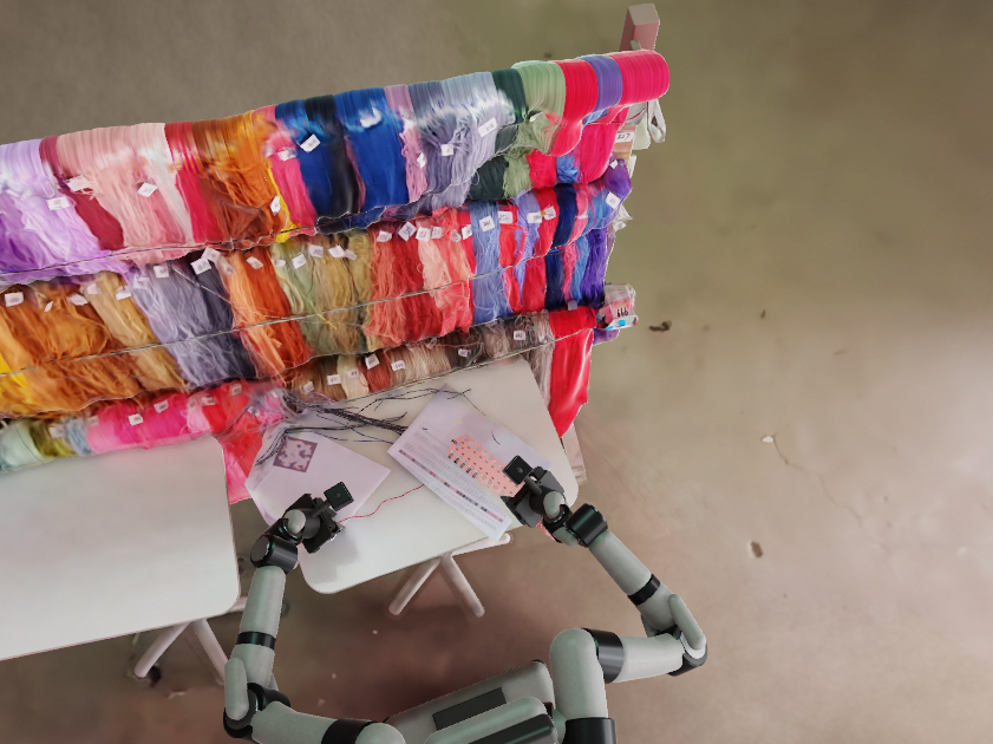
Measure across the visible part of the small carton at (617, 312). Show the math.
Real size ≈ 9.6 cm
Edges: (617, 283), (617, 329)
Size in pixels = 329 - 283 = 46 px
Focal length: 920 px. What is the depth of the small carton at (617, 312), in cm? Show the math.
Depth = focal length · real size / size in pixels = 920 · 9.6 / 46 = 192.0 cm
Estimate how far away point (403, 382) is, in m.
1.96
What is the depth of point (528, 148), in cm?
155.3
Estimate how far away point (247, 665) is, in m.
1.50
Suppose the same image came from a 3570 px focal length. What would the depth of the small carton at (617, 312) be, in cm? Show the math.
Depth = focal length · real size / size in pixels = 3570 · 9.6 / 46 = 745.0 cm
